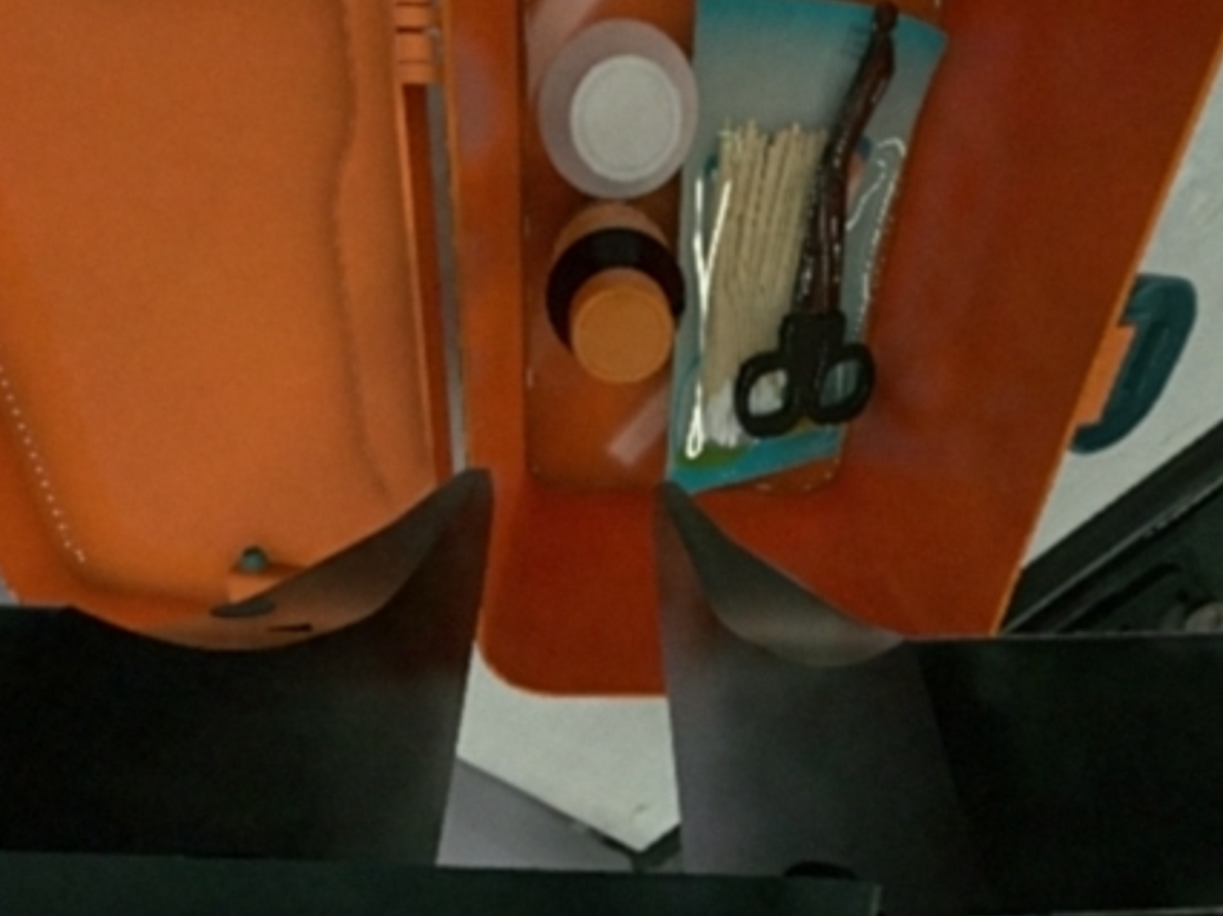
For the white bottle at column 633, row 127, the width is 1.1 inches.
The z-distance from the camera to the brown bottle at column 615, row 236 is 8.5 inches.
Of the white bottle at column 633, row 127 and the orange capped bottle at column 607, row 337, the one farther from the camera is the orange capped bottle.
From where the picture was taken, the black handled scissors is about 10.9 inches away.
The orange capped bottle at column 607, row 337 measures 1.1 inches across.
